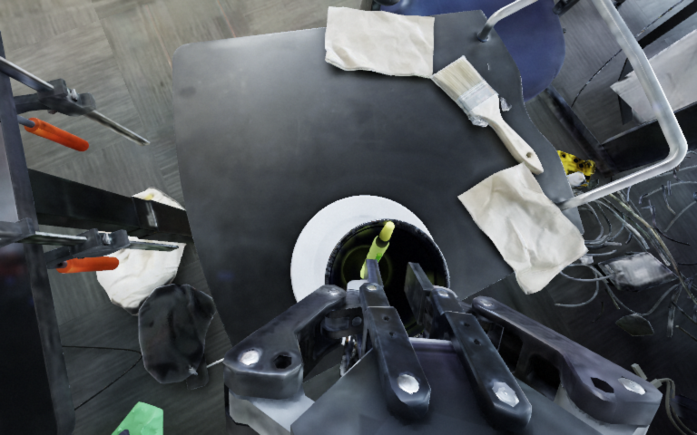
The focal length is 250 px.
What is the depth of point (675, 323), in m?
1.03
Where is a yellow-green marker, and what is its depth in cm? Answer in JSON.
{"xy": [385, 235], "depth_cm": 18.2}
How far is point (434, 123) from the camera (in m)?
0.37
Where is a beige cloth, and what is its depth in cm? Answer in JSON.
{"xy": [539, 224], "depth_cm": 34.5}
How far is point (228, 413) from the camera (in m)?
0.08
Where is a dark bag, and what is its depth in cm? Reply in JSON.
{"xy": [181, 352], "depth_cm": 85.6}
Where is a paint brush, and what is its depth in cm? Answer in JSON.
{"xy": [460, 88], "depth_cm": 36.3}
